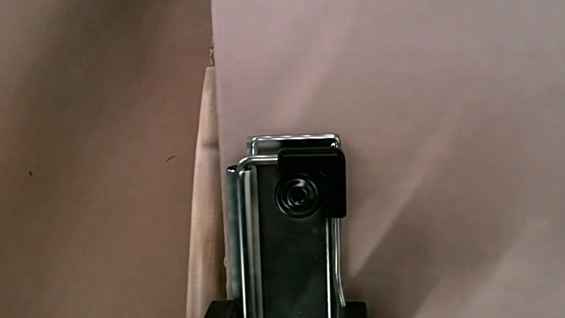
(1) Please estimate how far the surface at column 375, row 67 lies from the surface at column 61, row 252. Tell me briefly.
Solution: Around 46.0 cm.
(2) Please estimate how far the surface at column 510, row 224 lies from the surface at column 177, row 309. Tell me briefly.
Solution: Around 36.0 cm.
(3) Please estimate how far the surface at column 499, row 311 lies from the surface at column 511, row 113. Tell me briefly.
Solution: Around 4.7 cm.
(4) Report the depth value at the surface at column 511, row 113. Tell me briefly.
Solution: The surface at column 511, row 113 sits about 14.7 cm away.
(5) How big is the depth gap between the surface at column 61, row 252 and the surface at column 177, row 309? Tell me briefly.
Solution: Just about 7.3 cm.
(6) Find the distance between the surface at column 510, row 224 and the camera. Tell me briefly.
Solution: It's roughly 15.2 cm from the lens.
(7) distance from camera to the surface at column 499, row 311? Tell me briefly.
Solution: It's about 15.7 cm away.
